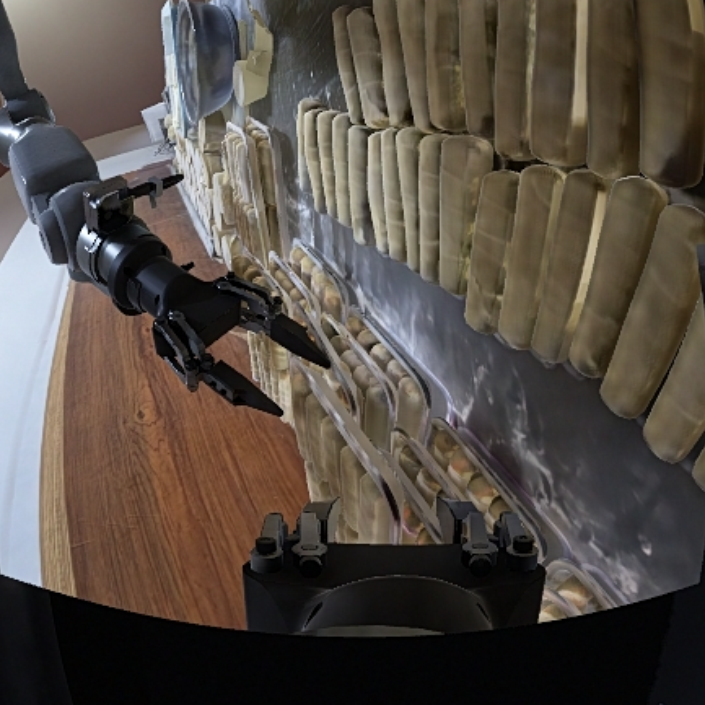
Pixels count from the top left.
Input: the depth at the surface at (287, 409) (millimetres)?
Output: 507
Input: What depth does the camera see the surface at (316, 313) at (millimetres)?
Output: 433
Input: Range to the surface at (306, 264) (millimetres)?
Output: 481
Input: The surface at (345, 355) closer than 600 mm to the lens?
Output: Yes.
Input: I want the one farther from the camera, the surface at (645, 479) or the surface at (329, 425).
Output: surface at (329, 425)
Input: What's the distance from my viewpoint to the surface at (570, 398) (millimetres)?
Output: 217
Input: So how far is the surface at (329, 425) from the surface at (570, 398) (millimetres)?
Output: 143
